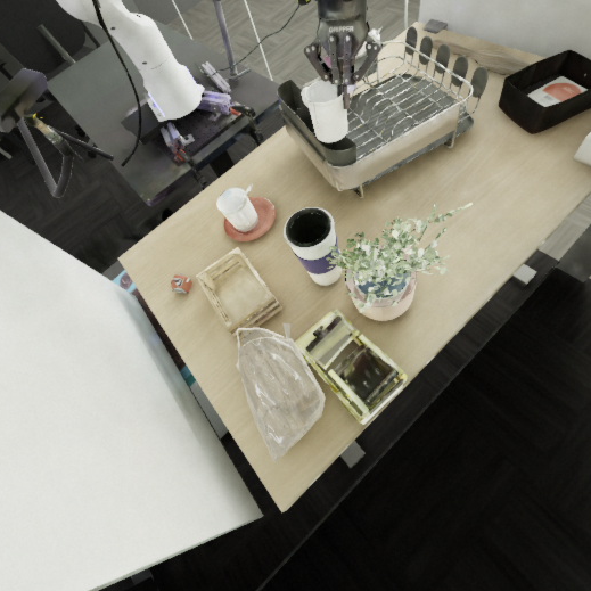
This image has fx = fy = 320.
The dish rack at (386, 156) and the green potted plant at (380, 268): which of them is farther from the lens? The dish rack.
Hey, which is nearer the camera, the wooden crate at (245, 310) or the white cup at (334, 118)? That would be the white cup.
Measure the white cup at (334, 118) to the yellow box at (363, 379), straight line. Roughly 45.8 cm.
